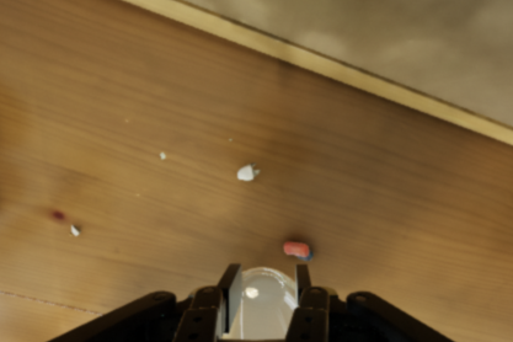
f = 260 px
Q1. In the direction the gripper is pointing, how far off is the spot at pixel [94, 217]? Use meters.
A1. Approximately 0.082 m.

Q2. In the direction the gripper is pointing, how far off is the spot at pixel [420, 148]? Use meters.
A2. Approximately 0.073 m.

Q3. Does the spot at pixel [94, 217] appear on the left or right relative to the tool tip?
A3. Left for the spot at pixel [94, 217].

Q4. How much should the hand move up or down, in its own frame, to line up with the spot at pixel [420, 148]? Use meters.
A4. Move the gripper 0.089 m up.

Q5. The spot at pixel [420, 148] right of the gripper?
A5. Yes

